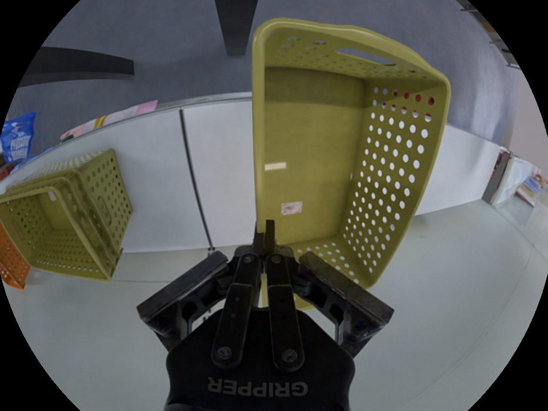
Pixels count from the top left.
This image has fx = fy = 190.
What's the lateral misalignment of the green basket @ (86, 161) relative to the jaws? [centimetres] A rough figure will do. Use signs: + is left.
25
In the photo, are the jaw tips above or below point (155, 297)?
Above.
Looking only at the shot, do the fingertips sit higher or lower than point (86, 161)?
Lower.
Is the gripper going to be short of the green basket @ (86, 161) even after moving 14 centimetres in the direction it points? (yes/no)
No.
